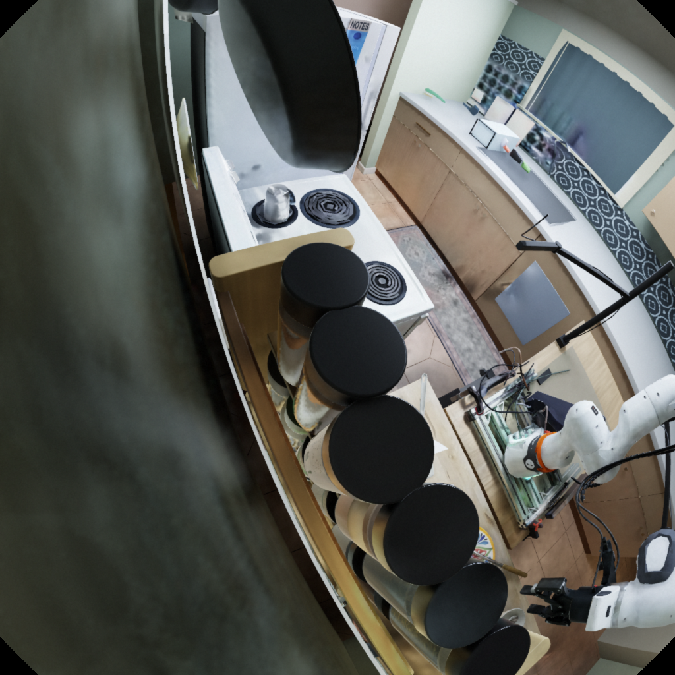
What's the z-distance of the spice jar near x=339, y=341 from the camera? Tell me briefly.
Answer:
Roughly 5 inches.
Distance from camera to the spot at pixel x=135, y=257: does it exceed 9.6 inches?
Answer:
Yes
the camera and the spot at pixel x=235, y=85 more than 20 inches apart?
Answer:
Yes
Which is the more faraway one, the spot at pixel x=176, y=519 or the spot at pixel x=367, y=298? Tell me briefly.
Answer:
That's the spot at pixel x=367, y=298.
